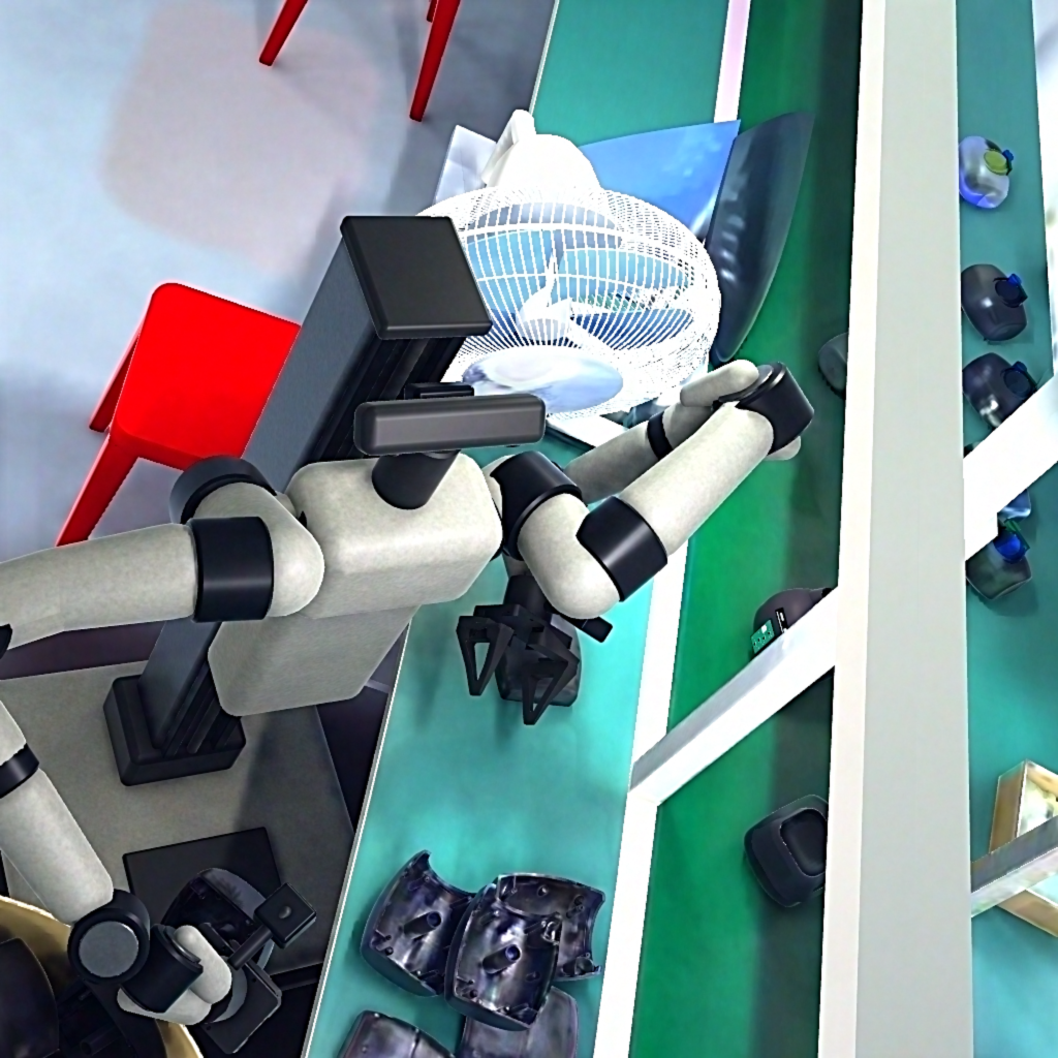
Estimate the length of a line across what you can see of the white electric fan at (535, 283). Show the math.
Physical size ≈ 34.8 cm
Edges: (430, 206), (674, 386)
Size in pixels = √((674 − 430)² + (386 − 206)²) = 303 px
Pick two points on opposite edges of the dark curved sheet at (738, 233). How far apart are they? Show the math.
Physical size ≈ 12.4 cm
Edges: (709, 226), (784, 246)
Size in pixels = √((784 − 709)² + (246 − 226)²) = 78 px
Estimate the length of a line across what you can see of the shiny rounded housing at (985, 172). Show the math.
Physical size ≈ 12.5 cm
Edges: (985, 139), (985, 207)
Size in pixels = 207 − 139 = 68 px
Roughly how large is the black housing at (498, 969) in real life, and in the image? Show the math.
Physical size ≈ 12.5 cm
Edges: (478, 1021), (522, 911)
Size in pixels = √((522 − 478)² + (1021 − 911)²) = 118 px
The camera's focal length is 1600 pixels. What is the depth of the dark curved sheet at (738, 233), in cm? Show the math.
Depth = focal length × physical size / size in pixels = 1600 × 12.4 / 78 = 254.4 cm
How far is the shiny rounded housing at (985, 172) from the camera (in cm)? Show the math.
Depth = focal length × physical size / size in pixels = 1600 × 12.5 / 68 = 294.1 cm
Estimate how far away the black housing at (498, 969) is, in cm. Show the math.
Depth = focal length × physical size / size in pixels = 1600 × 12.5 / 118 = 169.5 cm
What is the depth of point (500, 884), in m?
1.709
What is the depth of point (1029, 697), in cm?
221.9
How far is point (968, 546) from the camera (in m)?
1.411
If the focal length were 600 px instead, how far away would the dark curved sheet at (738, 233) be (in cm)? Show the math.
Depth = focal length × physical size / size in pixels = 600 × 12.4 / 78 = 95.4 cm
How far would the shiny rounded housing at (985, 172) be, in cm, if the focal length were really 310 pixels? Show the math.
Depth = focal length × physical size / size in pixels = 310 × 12.5 / 68 = 57.0 cm
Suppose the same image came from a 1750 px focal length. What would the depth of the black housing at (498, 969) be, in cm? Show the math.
Depth = focal length × physical size / size in pixels = 1750 × 12.5 / 118 = 185.4 cm
